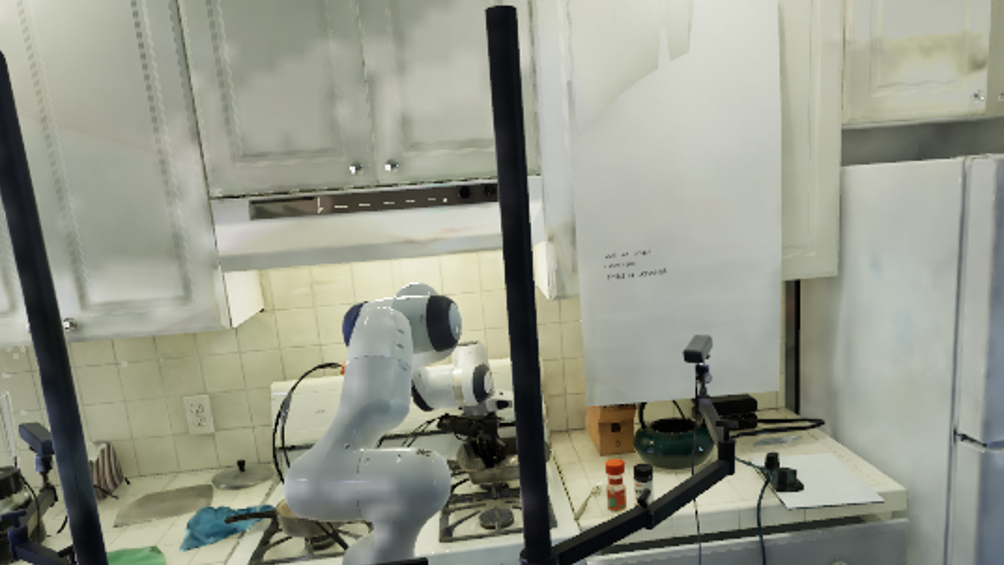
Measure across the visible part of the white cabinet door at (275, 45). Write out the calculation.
Physical size: about 37.8 cm
Edges: (187, 56), (360, 36)
Size in pixels = sqrt((360 - 187)^2 + (56 - 36)^2) = 174 px
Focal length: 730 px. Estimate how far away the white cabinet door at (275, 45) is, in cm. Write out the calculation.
Depth = focal length * physical size / size in pixels = 730 * 37.8 / 174 = 158.6 cm
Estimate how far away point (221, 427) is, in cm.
208.2
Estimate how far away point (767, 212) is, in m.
1.791
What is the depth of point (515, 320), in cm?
80.1
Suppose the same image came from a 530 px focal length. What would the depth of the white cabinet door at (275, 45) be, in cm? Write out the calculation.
Depth = focal length * physical size / size in pixels = 530 * 37.8 / 174 = 115.1 cm
